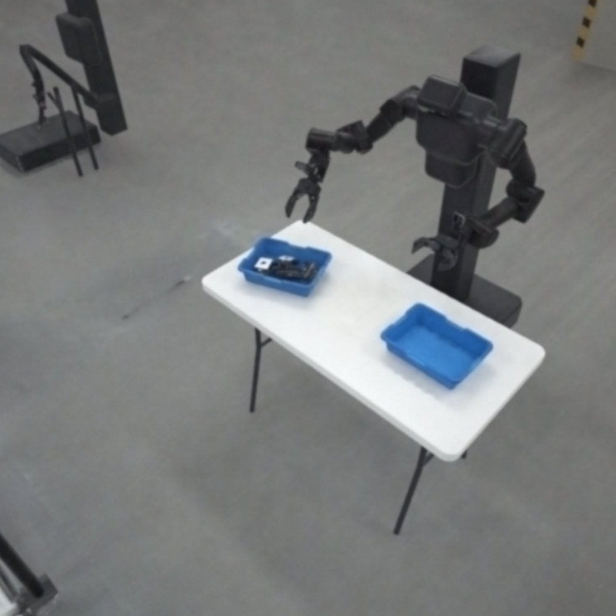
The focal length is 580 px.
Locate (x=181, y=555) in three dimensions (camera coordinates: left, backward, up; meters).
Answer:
(0.493, -2.263, -0.967)

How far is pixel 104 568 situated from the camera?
2229 mm

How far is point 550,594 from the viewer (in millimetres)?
2137

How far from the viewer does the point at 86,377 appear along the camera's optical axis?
2938 millimetres

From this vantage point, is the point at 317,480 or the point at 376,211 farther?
the point at 376,211

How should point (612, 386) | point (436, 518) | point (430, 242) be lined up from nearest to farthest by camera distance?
1. point (430, 242)
2. point (436, 518)
3. point (612, 386)

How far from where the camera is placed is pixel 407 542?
7.503 ft

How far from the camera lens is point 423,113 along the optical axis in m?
2.070

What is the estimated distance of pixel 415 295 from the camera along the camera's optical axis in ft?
7.314

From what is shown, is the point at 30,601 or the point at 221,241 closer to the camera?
the point at 30,601

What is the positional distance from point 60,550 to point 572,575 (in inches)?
78.04

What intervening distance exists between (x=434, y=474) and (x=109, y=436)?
1.486 m

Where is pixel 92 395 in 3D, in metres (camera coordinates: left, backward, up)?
(1.064, -2.854, -0.430)

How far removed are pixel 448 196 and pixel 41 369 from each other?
219.2 centimetres

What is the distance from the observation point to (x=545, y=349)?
9.969ft

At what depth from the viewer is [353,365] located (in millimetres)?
1973

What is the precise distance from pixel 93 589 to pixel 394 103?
6.997 feet

